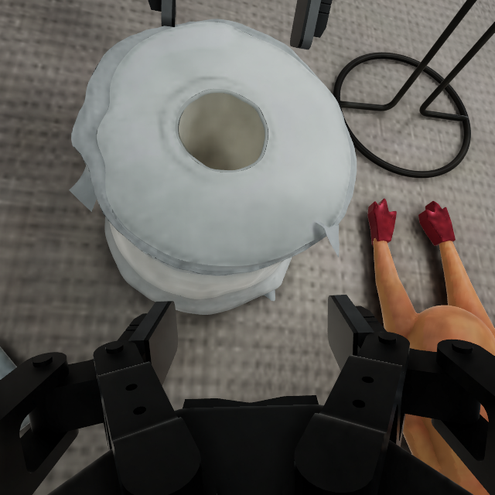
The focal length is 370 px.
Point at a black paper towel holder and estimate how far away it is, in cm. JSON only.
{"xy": [346, 69], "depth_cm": 31.9}
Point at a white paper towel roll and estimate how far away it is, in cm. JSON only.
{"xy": [157, 137], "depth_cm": 15.4}
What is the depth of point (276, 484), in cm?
6.2
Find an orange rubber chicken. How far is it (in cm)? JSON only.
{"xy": [441, 320], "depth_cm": 21.4}
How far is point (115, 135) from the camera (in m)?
0.152
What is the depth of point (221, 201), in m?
0.150
